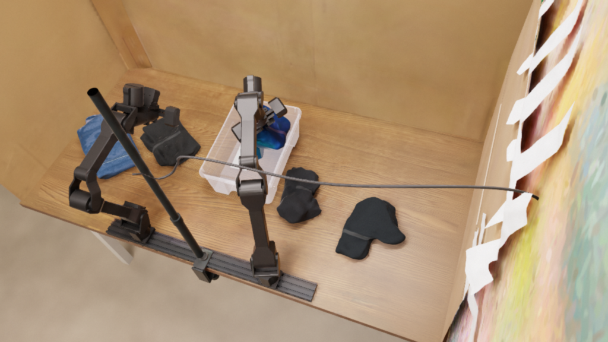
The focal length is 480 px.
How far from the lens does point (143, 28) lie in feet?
6.614

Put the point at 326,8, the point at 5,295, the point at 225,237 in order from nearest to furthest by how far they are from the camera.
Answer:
the point at 326,8 < the point at 225,237 < the point at 5,295

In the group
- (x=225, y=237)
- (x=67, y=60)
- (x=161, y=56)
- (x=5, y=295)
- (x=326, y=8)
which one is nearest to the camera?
(x=326, y=8)

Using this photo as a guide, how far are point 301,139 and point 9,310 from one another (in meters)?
1.790

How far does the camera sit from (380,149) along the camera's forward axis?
185.6cm

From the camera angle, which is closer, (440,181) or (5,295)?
(440,181)

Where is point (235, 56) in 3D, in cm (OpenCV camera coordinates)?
(-27.8, -46.3, 194.1)

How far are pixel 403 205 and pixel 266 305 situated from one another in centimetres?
97.9

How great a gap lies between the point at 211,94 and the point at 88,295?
1241 millimetres

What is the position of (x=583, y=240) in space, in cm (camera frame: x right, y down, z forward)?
(25.7, 6.4, 44.1)

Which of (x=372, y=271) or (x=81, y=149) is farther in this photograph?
(x=81, y=149)

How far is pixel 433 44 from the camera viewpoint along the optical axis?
154.7 cm

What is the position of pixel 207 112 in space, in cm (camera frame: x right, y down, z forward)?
(-41.2, -25.0, 204.7)

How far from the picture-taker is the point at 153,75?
2.207 m

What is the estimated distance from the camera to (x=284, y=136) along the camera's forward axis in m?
1.680

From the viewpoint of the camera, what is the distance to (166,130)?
1.969 metres

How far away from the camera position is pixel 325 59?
177.2cm

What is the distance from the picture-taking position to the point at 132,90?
4.706 feet

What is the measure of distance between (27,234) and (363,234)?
2053mm

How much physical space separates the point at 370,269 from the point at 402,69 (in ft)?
2.294

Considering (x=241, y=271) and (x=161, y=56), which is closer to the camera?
(x=241, y=271)

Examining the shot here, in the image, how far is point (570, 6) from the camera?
2.772 ft

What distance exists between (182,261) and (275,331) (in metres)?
0.780
